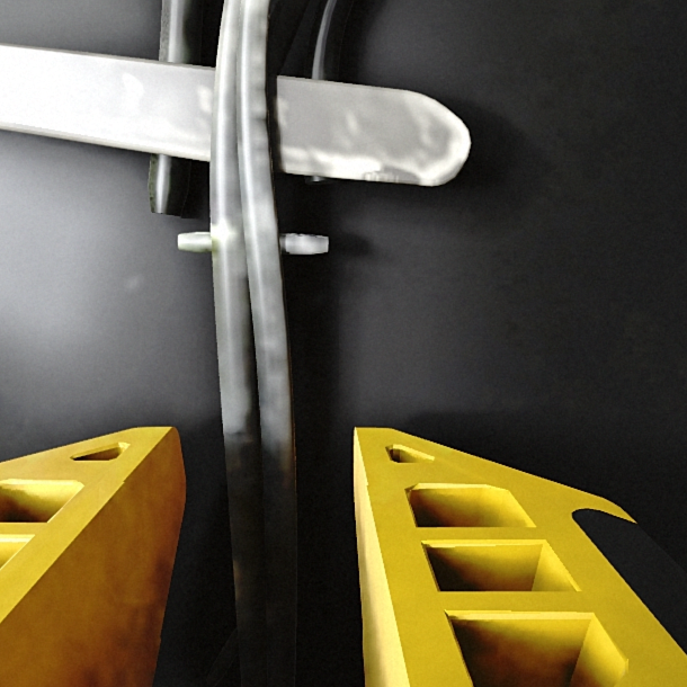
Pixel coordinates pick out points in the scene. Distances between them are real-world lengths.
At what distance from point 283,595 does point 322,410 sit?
0.029 metres

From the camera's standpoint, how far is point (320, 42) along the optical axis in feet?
0.312

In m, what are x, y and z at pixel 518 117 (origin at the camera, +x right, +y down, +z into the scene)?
(0.027, -0.034, 0.102)

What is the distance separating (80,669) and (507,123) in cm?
9.0

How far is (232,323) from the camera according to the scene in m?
0.095

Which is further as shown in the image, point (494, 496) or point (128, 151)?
point (128, 151)

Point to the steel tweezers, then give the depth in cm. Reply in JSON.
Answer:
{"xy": [268, 591], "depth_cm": 10.5}

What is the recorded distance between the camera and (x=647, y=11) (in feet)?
0.331

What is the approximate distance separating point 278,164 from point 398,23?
0.030m

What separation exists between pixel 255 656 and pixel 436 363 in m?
0.055

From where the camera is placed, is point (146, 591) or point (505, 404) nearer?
point (146, 591)

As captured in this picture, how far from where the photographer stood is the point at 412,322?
0.106 meters

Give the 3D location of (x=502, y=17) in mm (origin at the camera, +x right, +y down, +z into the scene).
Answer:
(24, -48, 100)

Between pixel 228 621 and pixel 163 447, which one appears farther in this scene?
pixel 228 621

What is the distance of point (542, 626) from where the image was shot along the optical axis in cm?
5.1

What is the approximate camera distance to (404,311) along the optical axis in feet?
0.348

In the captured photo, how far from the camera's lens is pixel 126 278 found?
10.5 cm

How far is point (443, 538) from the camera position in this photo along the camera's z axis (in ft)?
0.203
